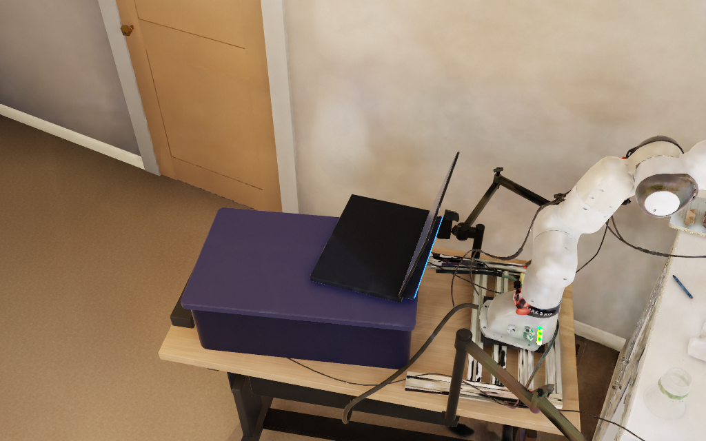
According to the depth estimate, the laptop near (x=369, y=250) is 1.92 m from the camera.
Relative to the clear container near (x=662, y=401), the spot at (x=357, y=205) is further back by 0.53 m.
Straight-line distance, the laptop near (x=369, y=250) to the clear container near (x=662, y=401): 0.83 m.
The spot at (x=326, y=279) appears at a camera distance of 1.84 m.
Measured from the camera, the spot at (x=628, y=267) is 2.67 m away.
